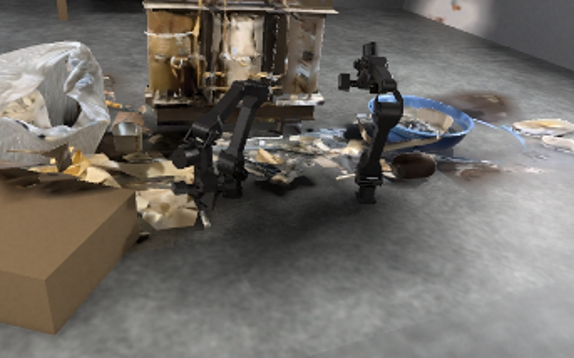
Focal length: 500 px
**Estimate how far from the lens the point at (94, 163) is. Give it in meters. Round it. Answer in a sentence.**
The point at (94, 163) sits about 1.6 metres away.

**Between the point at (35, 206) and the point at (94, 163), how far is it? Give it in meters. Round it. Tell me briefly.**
Close to 0.4 metres.

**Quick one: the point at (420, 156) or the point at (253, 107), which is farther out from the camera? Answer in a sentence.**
The point at (420, 156) is the more distant one.

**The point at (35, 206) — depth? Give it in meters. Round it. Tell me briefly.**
Estimated at 1.3 metres.

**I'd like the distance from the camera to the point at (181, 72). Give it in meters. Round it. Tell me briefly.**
1.9 metres or so.

